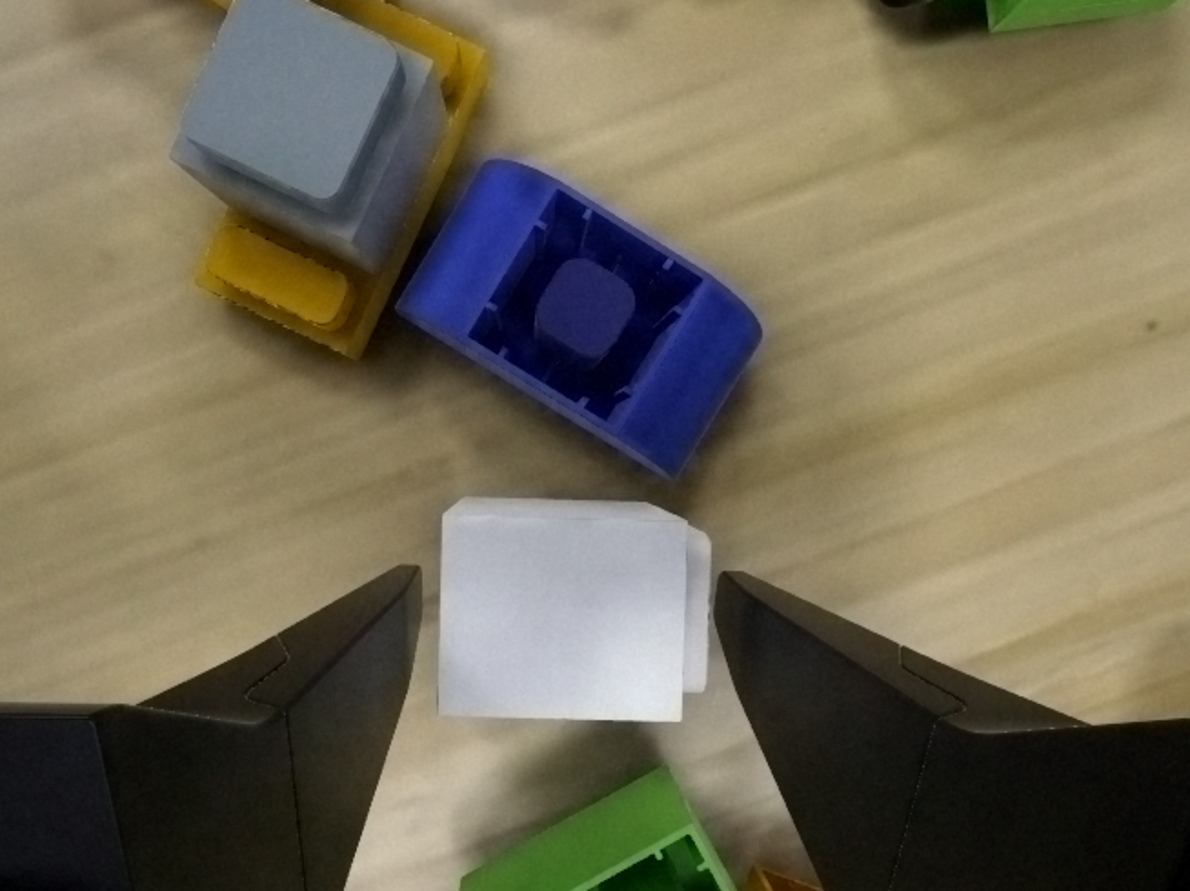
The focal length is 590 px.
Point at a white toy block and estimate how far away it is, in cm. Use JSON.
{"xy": [626, 628], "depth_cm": 9.2}
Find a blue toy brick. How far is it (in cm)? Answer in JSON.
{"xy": [523, 320], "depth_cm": 11.7}
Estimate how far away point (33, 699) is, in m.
0.124
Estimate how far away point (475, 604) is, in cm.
9.2
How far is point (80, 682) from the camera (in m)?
0.124
